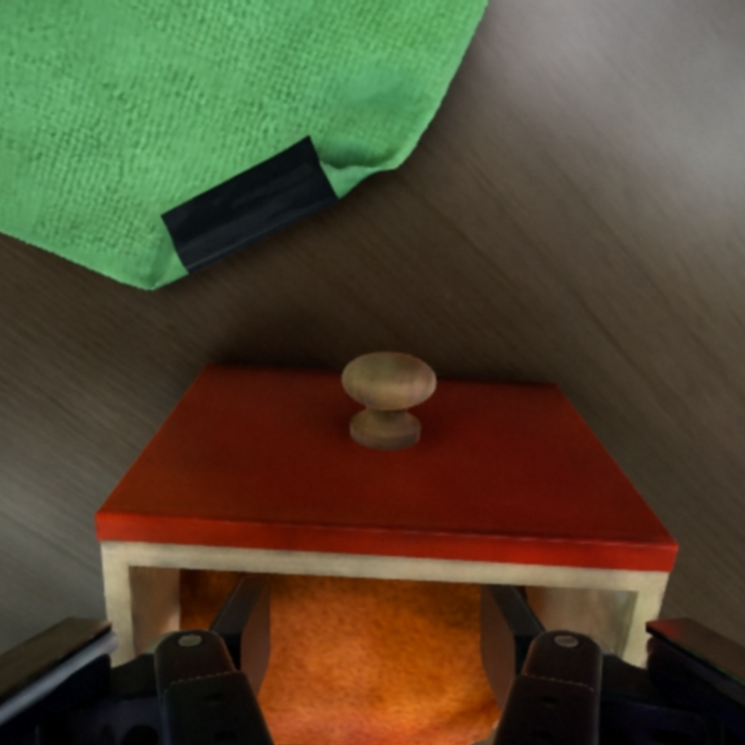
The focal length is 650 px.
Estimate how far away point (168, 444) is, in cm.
15.3
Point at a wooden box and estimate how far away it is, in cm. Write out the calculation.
Position in the image: (235, 480)
Opposite edges: (99, 508), (651, 510)
Size in pixels = sqrt((651 - 99)^2 + (510 - 508)^2) = 552 px
Real size ≈ 11.3 cm
Distance from the camera = focal length * real size / size in pixels = 650 * 11.3 / 552 = 13.3 cm
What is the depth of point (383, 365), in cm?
15.3
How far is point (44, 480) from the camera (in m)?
0.23
